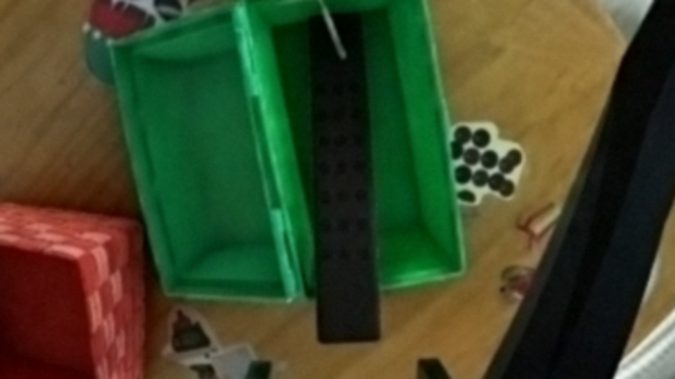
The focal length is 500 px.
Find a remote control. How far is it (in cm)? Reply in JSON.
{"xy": [335, 163], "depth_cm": 22.5}
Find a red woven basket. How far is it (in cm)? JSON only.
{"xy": [32, 368], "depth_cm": 28.4}
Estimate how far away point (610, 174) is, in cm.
2.0
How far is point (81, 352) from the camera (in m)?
0.291
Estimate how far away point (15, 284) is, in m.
0.282
